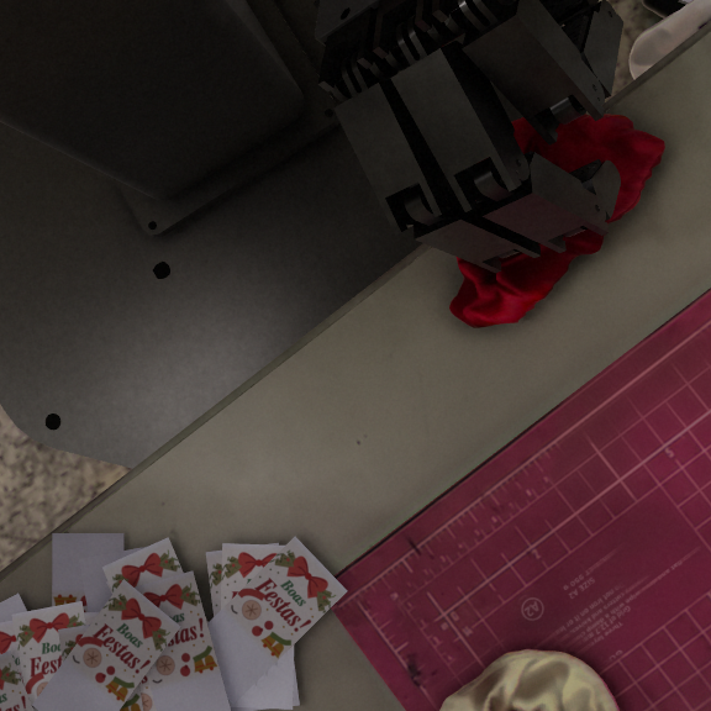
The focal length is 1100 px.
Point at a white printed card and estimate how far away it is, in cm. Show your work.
Location: (119, 648)
Edge pixels: (77, 642), (136, 685)
Size in pixels = sqrt((136 - 77)**2 + (685 - 642)**2) = 73 px
True size ~ 3.5 cm
Depth = focal length * true size / size in pixels = 1100 * 3.5 / 73 = 52.7 cm
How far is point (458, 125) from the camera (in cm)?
40.1
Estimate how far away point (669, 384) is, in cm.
49.9
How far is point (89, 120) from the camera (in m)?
0.644
